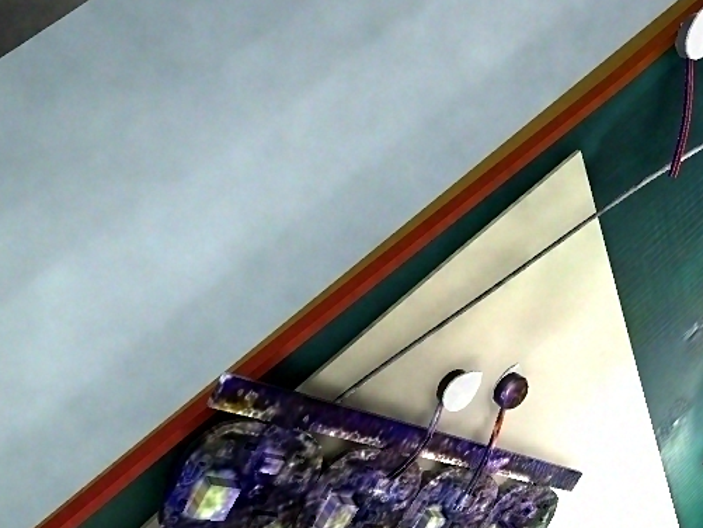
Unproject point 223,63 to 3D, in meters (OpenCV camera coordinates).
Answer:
(-0.180, -0.280, 0.853)

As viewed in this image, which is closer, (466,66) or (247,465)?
(247,465)

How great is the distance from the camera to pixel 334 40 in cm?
93.0

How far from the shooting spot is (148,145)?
32.95 inches

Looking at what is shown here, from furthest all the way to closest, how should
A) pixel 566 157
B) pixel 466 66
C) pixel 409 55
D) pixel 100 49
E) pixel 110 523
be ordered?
pixel 466 66 → pixel 409 55 → pixel 100 49 → pixel 566 157 → pixel 110 523

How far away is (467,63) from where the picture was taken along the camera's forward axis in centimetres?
107.9

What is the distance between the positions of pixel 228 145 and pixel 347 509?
33.13 inches

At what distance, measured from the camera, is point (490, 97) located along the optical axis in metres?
1.134

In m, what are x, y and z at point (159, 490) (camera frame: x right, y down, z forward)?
(-0.030, 0.035, 0.092)

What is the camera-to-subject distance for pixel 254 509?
0.098 meters

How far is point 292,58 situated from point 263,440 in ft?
2.883

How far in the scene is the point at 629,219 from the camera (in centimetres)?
13.1

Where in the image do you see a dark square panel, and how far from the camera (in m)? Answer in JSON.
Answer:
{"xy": [221, 520], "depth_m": 0.093}

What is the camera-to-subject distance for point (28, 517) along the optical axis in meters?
0.943

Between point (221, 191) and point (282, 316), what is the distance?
0.260 metres

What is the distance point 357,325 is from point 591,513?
0.361ft

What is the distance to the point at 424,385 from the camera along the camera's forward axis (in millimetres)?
113
